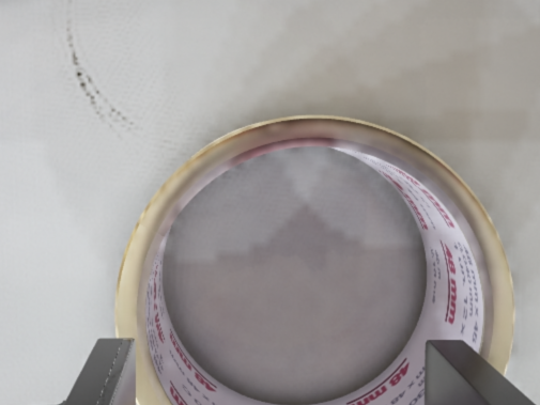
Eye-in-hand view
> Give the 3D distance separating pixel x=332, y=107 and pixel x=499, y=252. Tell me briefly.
roughly 67 mm
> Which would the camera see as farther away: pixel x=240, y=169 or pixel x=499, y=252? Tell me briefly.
Probably pixel x=240, y=169.
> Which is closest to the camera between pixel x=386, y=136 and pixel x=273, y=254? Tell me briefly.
pixel x=386, y=136
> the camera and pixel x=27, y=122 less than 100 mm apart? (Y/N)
N
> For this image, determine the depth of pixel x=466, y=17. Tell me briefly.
Pixel x=466, y=17 sits about 214 mm away.
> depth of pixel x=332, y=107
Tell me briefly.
Looks like 213 mm.
